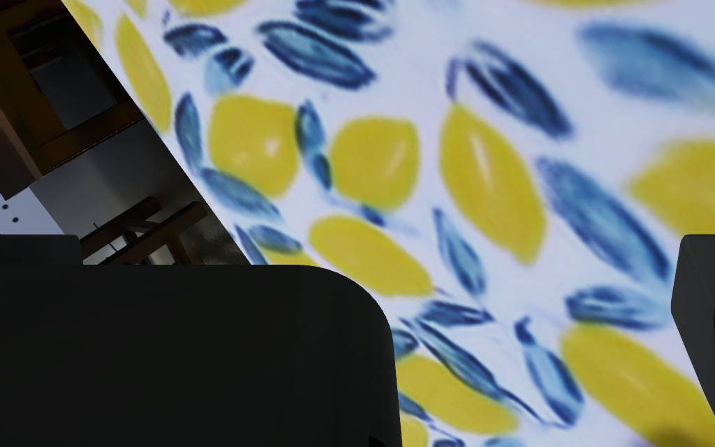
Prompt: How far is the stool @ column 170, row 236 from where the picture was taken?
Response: It's 76.9 in away.

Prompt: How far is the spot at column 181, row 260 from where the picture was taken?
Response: It's 78.8 in away.

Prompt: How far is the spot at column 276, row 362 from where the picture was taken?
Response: It's 1.4 in away.

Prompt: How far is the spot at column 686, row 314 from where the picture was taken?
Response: It's 4.9 in away.

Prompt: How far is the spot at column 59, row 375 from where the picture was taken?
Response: It's 1.4 in away.

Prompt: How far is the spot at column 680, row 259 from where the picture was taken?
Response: It's 4.9 in away.

